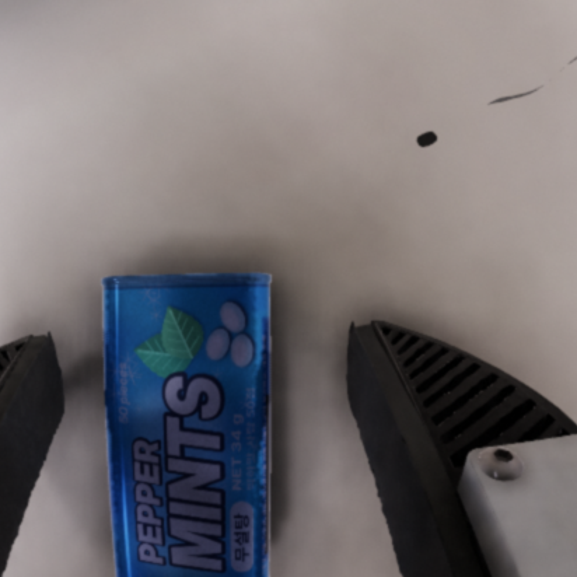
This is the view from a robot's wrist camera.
Which has the lower depth value, the spot at <163, 387> or the spot at <311, 413>? Tell me briefly.

Should be the spot at <163, 387>.

So how far away from us is the spot at <409, 315> in this picture? Tell me briefly.

About 141 mm from the camera.

What depth does the camera see the spot at <349, 464> at? Tell me briefly.

137 mm from the camera.

need distance the spot at <349, 464> to the spot at <311, 413>
Tell me briefly.

~18 mm

